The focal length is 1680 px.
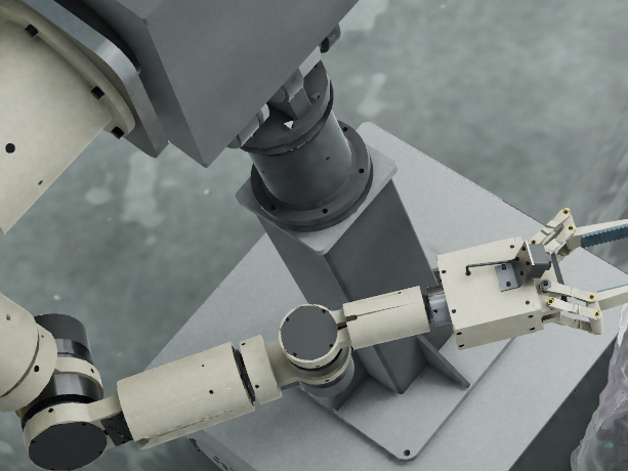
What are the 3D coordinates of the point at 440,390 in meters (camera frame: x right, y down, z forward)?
(0.162, 0.199, 2.148)

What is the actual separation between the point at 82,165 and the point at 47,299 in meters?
0.259

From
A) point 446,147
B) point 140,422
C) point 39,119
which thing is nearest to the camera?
point 39,119

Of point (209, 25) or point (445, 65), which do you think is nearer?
point (209, 25)

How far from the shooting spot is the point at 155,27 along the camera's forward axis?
1321mm

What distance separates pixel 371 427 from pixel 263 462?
150mm

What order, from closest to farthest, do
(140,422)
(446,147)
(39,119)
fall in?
1. (39,119)
2. (140,422)
3. (446,147)

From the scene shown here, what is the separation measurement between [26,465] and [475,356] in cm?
83.0

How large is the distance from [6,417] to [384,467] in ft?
2.623

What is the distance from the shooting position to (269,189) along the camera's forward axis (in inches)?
72.34

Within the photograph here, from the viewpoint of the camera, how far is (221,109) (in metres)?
1.496

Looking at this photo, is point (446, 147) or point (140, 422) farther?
point (446, 147)

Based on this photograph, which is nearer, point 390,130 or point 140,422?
point 140,422

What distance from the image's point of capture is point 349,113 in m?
2.798

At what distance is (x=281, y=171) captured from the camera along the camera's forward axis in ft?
5.815

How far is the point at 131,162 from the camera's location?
287.0 centimetres

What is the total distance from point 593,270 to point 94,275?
0.933 metres

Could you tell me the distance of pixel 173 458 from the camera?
2.561m

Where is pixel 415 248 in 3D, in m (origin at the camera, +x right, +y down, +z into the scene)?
(0.121, 0.015, 1.998)

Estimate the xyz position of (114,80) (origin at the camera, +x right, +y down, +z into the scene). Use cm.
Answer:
(-15.8, -12.3, 134.3)

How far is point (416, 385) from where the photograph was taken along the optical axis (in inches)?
85.09

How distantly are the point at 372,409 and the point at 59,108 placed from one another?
2.985 feet

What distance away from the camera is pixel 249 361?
1556 mm
